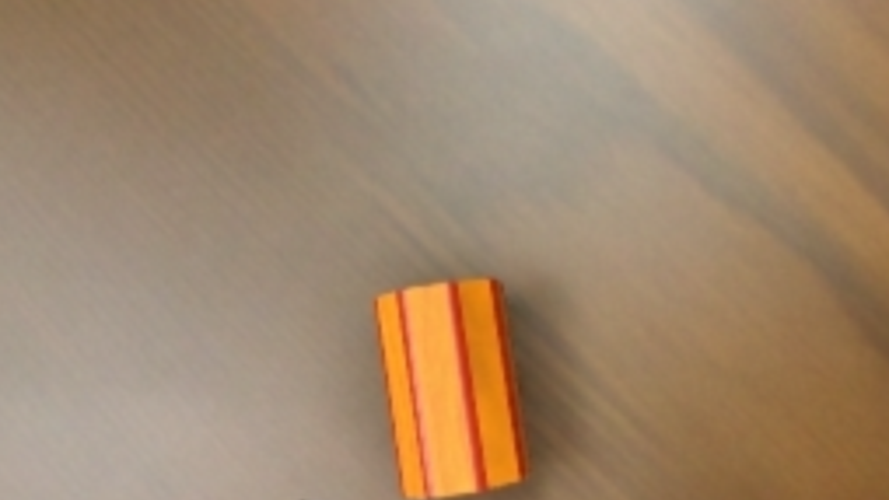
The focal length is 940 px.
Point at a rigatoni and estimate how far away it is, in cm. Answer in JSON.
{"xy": [442, 354], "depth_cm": 15.1}
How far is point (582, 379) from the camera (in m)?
0.171
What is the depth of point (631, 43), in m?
0.175
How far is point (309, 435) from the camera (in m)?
0.174
